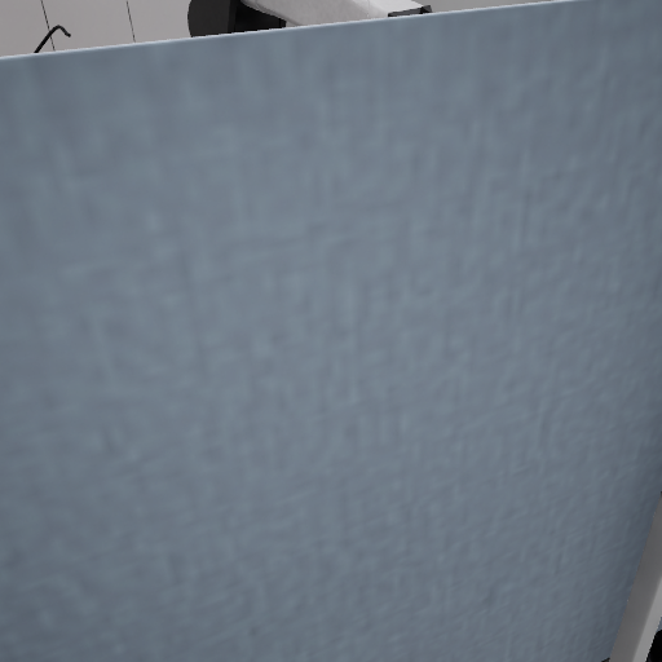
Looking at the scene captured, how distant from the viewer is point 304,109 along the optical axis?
215mm

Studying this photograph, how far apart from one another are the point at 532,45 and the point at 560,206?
0.239 feet

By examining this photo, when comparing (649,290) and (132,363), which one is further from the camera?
(649,290)

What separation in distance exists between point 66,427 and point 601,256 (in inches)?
9.95

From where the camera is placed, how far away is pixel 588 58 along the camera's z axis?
0.827ft

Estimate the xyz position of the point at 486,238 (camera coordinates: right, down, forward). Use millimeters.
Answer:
(68, -40, 274)

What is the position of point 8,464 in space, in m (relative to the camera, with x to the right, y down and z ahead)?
(-0.118, 0.049, 0.232)

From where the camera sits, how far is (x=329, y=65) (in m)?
0.211

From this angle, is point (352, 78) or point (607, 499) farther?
point (607, 499)

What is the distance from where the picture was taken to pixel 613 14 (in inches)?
9.73

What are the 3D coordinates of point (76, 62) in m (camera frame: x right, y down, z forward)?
(-0.073, -0.077, 0.182)

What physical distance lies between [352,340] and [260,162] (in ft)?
0.289

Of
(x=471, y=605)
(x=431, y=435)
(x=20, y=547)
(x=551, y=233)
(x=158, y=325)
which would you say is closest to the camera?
(x=158, y=325)

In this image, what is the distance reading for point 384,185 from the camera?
0.791 ft

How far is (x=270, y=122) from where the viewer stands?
8.36 inches

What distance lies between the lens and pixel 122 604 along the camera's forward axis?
0.943ft

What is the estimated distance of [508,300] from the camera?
297 mm

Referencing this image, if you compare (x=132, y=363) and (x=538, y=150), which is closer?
(x=132, y=363)

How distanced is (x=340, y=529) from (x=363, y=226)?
0.535 feet

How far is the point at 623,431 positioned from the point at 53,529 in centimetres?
32.3

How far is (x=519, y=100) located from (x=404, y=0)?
0.388m

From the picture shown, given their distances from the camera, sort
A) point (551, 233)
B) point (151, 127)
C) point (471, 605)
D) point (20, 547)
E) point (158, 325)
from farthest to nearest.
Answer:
point (471, 605) → point (551, 233) → point (20, 547) → point (158, 325) → point (151, 127)

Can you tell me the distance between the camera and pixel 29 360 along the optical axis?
0.217m
